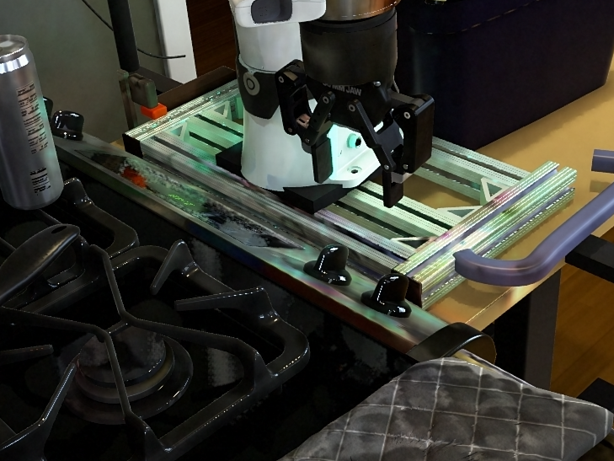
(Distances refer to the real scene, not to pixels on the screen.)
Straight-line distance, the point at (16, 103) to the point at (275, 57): 30.0 cm.
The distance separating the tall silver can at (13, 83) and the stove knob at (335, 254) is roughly 32.4 cm.
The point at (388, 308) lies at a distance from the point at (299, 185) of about 29.0 cm.
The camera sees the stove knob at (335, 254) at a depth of 86.8 cm.
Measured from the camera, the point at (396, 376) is 73.1 cm away.
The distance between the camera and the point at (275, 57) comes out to 99.9 cm.
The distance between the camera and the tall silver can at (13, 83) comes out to 79.9 cm.
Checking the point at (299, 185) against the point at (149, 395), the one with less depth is the point at (149, 395).
